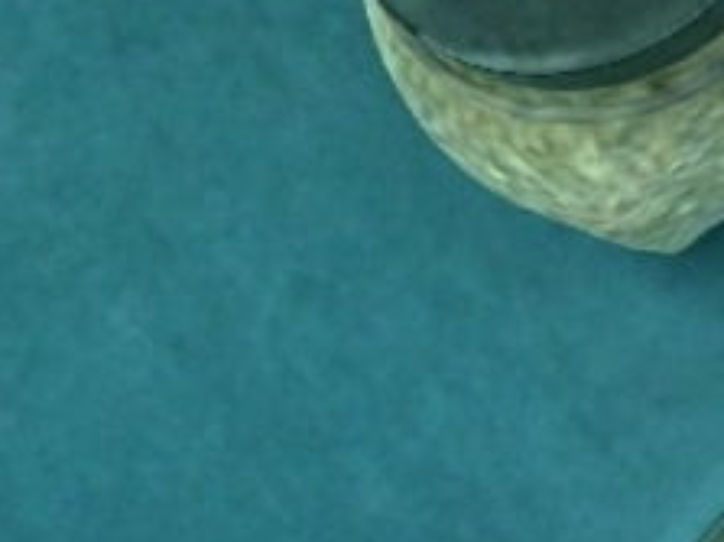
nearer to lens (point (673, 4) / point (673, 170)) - Point (673, 4).
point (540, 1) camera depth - 8.1 inches.
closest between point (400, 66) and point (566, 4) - Point (566, 4).
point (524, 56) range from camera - 8.1 inches.
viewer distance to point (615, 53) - 7.9 inches.
